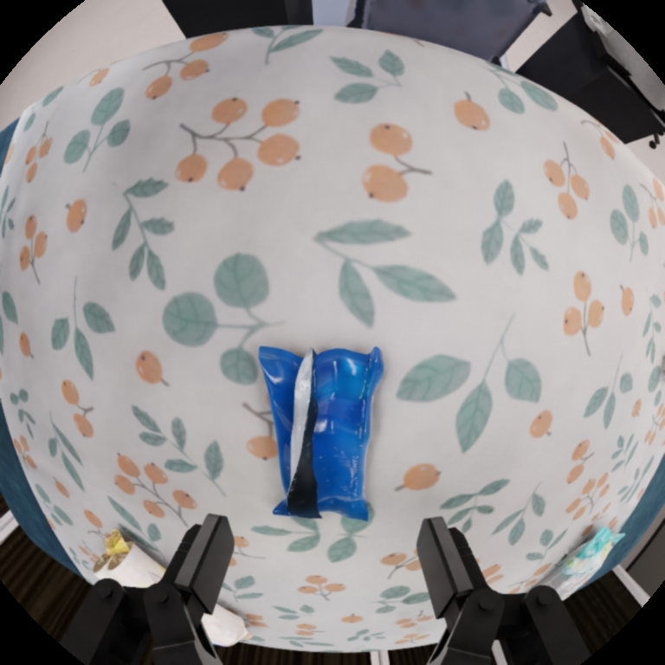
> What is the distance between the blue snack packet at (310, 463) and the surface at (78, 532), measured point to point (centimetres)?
36.8 cm.
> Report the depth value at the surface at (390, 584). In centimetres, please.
19.4 cm.
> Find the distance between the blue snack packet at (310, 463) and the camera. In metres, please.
0.135 m.
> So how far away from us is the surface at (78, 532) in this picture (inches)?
7.6 in.
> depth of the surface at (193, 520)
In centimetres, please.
17.6 cm.
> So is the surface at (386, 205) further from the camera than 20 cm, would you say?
No.
